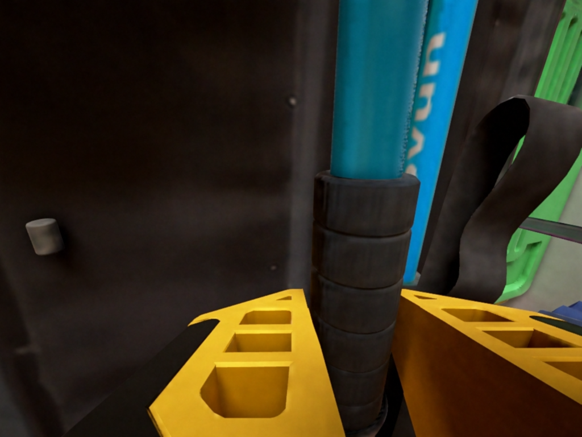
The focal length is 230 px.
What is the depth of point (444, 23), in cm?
9.1
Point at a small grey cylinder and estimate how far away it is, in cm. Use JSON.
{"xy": [48, 239], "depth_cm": 7.6}
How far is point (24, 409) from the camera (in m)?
0.098
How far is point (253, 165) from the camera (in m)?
0.100
